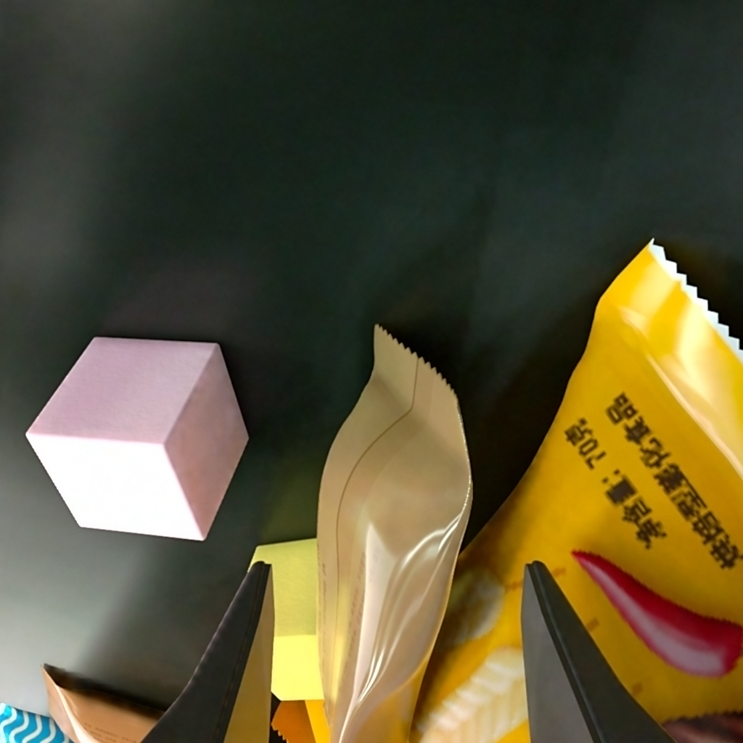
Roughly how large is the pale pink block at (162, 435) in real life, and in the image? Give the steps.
True size ~ 5.3 cm
Edges: (34, 421), (245, 445)
Size in pixels = sqrt((245 - 34)**2 + (445 - 421)**2) = 212 px
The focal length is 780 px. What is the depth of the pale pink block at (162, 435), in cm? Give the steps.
Depth = focal length * true size / size in pixels = 780 * 5.3 / 212 = 19.5 cm
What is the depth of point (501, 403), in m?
0.187
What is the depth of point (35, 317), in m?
0.200
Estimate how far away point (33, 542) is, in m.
0.282
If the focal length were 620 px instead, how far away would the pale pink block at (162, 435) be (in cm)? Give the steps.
Depth = focal length * true size / size in pixels = 620 * 5.3 / 212 = 15.5 cm
